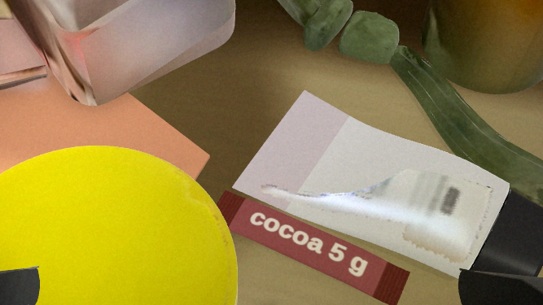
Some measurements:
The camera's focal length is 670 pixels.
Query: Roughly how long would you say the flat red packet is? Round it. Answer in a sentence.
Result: The true length of the flat red packet, not its pixel size, is 3 inches.
